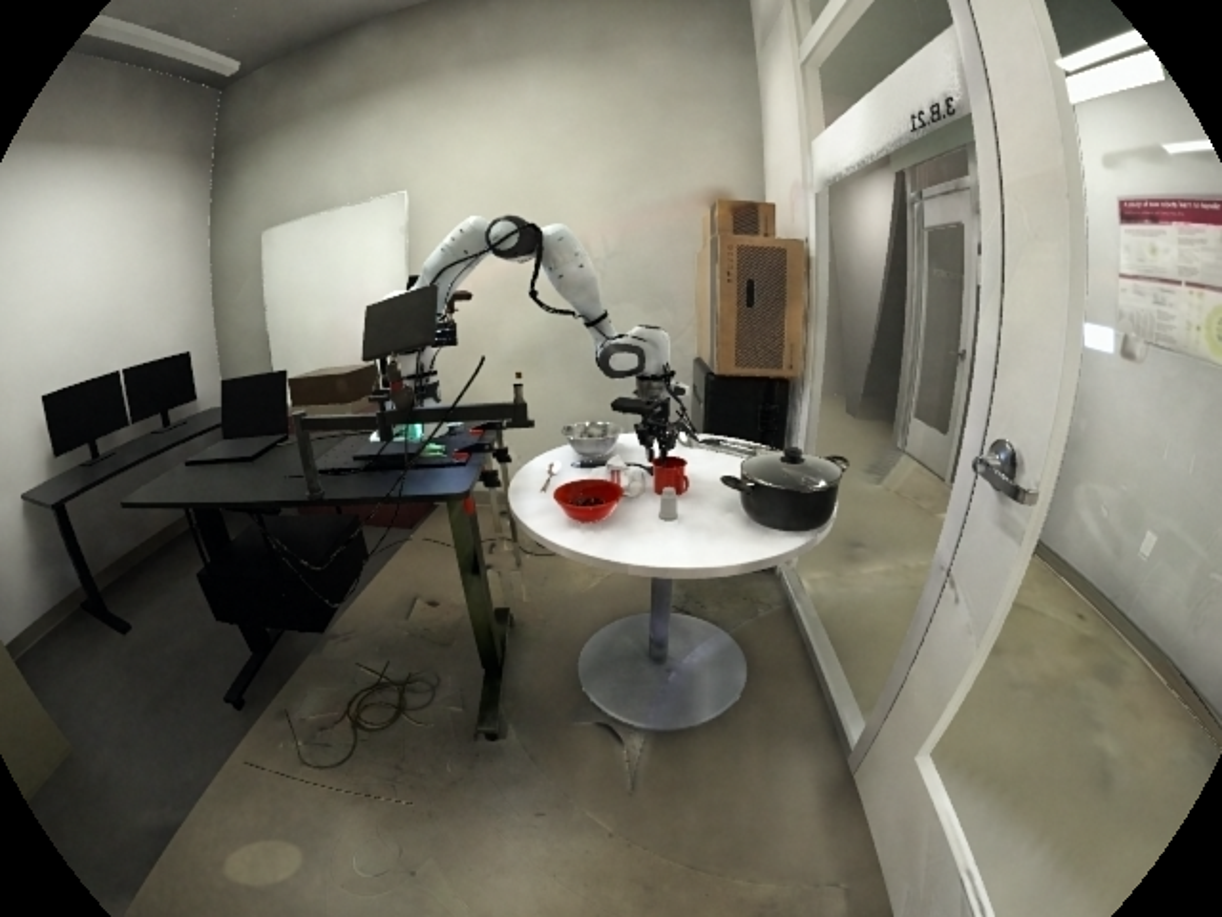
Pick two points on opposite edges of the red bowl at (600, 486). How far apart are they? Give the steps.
Actual span ≈ 13.8 cm
Opposite edges: (556, 501), (618, 501)
Span in pixels = 618 - 556 = 62 px
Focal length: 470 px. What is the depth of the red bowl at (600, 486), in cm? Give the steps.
Depth = focal length * actual span / span in pixels = 470 * 13.8 / 62 = 104.6 cm
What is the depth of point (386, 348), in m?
0.647
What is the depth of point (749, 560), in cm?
88.2
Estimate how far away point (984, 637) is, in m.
0.615
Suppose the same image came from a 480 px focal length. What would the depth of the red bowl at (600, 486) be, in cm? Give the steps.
Depth = focal length * actual span / span in pixels = 480 * 13.8 / 62 = 106.8 cm
